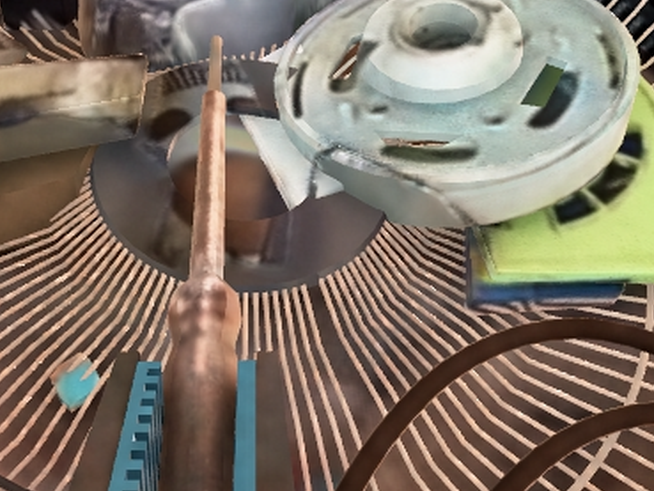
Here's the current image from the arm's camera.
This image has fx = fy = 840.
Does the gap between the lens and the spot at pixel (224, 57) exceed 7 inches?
yes
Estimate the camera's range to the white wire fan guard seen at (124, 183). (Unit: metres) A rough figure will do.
0.24 metres
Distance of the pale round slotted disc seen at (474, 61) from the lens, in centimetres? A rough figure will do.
26 centimetres
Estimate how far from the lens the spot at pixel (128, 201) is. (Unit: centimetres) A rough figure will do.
24 centimetres
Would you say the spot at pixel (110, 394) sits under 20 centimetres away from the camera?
yes
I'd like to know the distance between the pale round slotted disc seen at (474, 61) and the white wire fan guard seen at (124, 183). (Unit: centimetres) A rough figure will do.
11 centimetres
